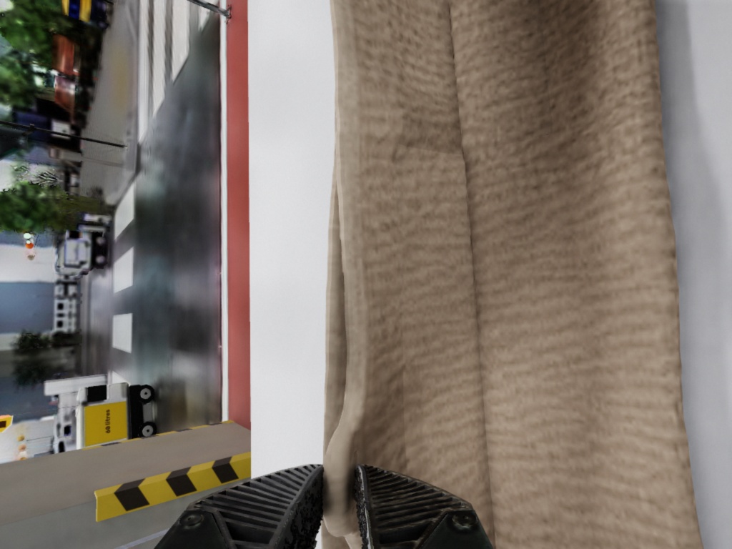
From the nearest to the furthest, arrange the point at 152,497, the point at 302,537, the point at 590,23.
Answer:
the point at 302,537
the point at 590,23
the point at 152,497

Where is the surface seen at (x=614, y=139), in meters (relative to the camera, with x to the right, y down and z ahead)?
(0.097, -0.053, 0.162)

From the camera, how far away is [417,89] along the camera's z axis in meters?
0.189

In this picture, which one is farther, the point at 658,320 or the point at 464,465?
the point at 464,465

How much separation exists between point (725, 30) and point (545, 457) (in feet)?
0.586

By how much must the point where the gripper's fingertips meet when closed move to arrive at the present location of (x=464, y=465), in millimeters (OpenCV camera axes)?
(54, 17, 50)

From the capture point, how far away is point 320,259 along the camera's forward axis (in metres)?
0.357

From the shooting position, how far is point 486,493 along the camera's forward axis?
197 mm

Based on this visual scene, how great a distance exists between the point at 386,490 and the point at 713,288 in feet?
0.447

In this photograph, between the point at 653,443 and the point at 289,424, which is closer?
the point at 653,443

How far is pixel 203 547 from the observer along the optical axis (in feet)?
0.279

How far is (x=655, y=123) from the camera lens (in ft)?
0.506

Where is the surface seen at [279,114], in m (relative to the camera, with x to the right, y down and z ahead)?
(-0.090, -0.165, 0.428)

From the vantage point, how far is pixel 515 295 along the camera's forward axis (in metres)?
0.190

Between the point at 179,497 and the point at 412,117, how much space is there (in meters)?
2.029

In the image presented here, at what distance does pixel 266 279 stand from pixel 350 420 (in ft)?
1.010

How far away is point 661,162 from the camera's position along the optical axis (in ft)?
0.496

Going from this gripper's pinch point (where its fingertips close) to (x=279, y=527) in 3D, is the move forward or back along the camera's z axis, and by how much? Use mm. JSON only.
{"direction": "back", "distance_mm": 52}

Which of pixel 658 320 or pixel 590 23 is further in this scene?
pixel 590 23

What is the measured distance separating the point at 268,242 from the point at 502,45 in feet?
0.993

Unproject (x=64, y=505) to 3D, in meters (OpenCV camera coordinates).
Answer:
(-1.117, 0.854, 1.536)

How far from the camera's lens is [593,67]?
173 mm

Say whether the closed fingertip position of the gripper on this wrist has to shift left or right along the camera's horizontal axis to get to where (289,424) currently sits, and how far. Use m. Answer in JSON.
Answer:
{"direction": "left", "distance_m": 0.064}

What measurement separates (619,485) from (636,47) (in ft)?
0.549

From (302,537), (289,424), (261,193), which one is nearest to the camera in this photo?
(302,537)

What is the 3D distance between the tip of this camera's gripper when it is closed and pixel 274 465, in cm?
30.2

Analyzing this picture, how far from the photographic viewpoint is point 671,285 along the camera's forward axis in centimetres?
14.6
